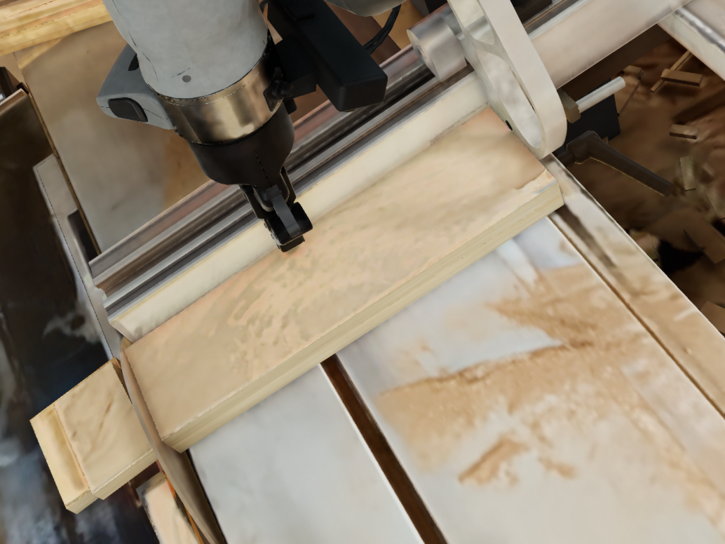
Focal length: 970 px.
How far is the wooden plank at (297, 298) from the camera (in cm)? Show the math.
Actual size ≈ 37.4 cm
Opposite edges: (144, 399), (527, 148)
Size in the image = √((527 − 144)² + (399 − 148)²) = 458 px
Depth = focal length × actual size ÷ size in the image = 970 × 37.4 ÷ 458 = 79.2 cm
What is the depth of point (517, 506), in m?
0.682
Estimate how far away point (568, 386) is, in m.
0.709
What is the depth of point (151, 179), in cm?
97.8
